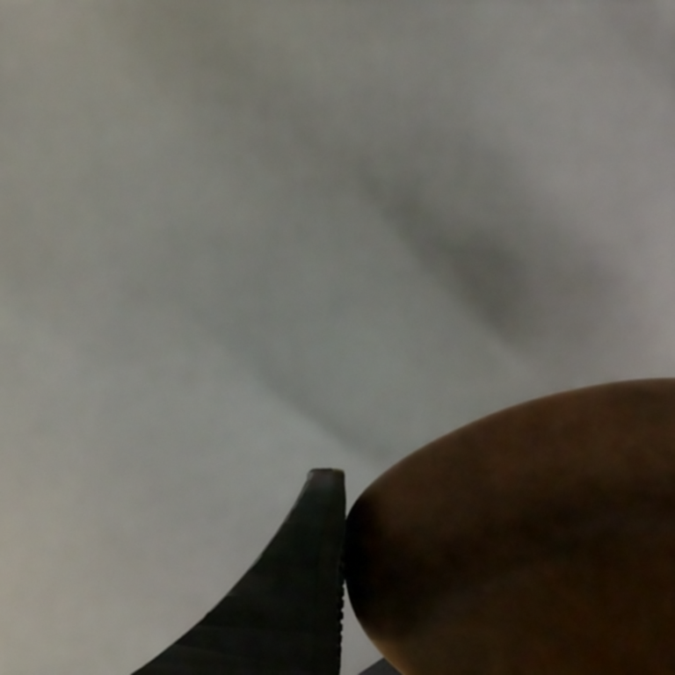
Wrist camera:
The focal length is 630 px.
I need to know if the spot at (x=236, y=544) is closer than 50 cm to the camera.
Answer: Yes
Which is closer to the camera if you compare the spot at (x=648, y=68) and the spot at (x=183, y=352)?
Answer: spot at (x=648, y=68)
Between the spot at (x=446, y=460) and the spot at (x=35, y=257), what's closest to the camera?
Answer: spot at (x=446, y=460)
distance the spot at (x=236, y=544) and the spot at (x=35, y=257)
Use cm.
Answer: 12.2
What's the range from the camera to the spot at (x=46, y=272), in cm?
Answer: 18.4
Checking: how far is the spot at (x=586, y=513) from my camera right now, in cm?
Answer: 8.8
